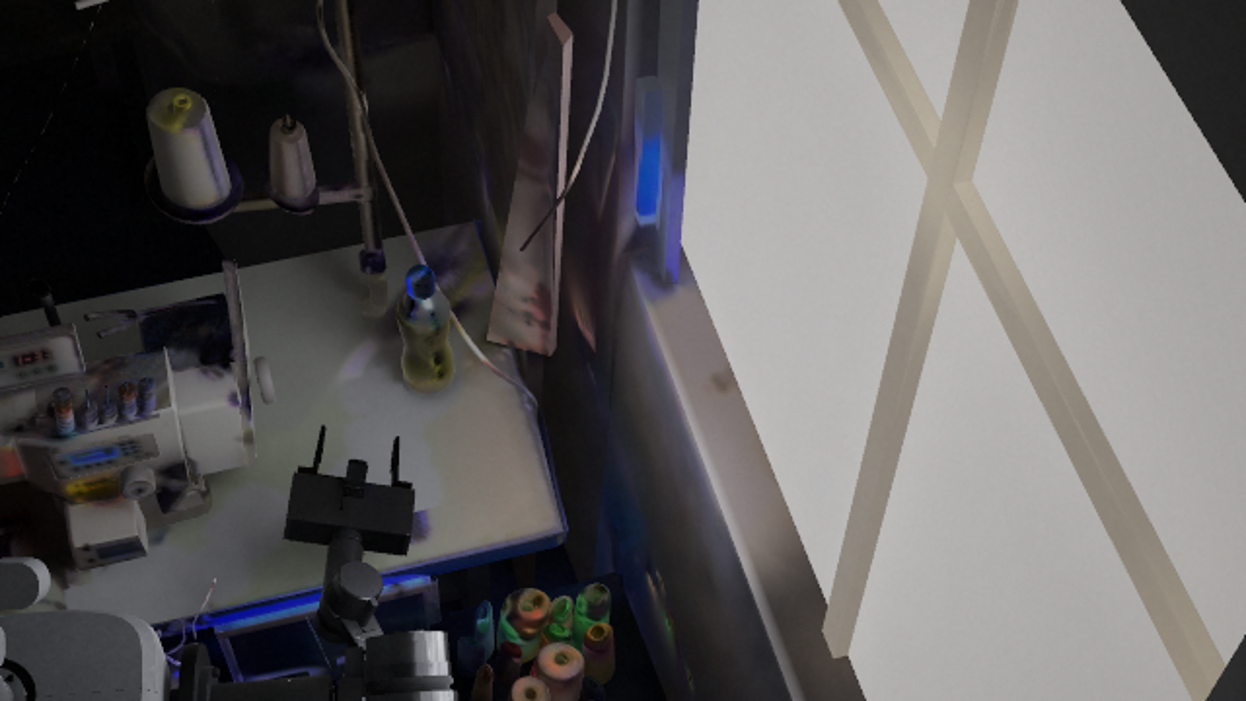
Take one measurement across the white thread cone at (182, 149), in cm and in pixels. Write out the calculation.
True size: about 8.8 cm
Endpoints: (156, 157), (217, 139)
Size in the image = sqrt((217 - 156)^2 + (157 - 139)^2) = 64 px
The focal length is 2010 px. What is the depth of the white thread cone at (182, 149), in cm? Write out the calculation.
Depth = focal length * true size / size in the image = 2010 * 8.8 / 64 = 276.4 cm
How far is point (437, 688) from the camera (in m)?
2.01
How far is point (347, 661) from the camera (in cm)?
203.8
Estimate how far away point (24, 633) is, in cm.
196.0
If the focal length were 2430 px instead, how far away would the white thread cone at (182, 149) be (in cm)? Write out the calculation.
Depth = focal length * true size / size in the image = 2430 * 8.8 / 64 = 334.1 cm
